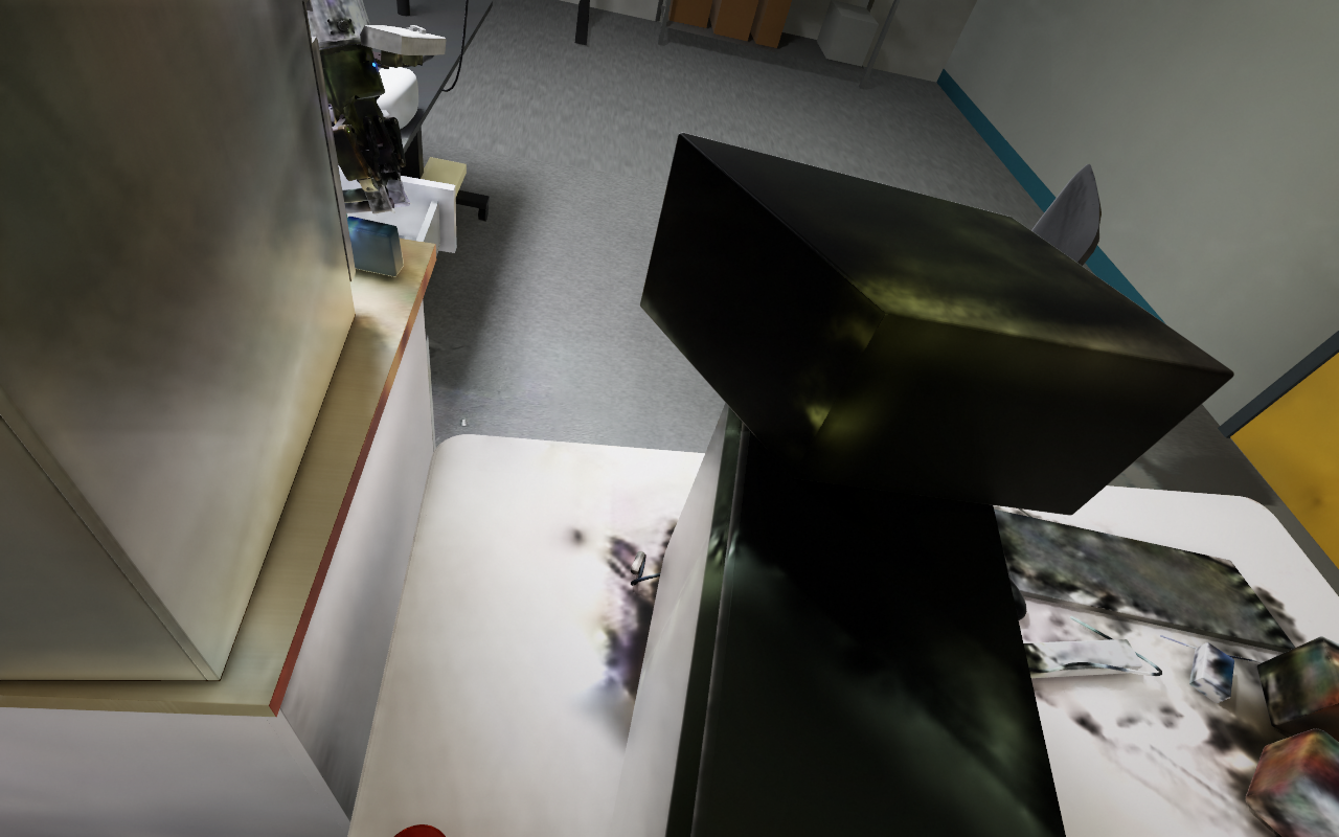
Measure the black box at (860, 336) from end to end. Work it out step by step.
True size ≈ 41.8 cm
Edge pixels: (645, 281), (1183, 419)
Apparent size = √((1183 - 645)² + (419 - 281)²) = 555 px
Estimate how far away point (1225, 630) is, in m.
1.01
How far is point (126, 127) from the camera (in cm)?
35.2
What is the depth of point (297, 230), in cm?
60.9
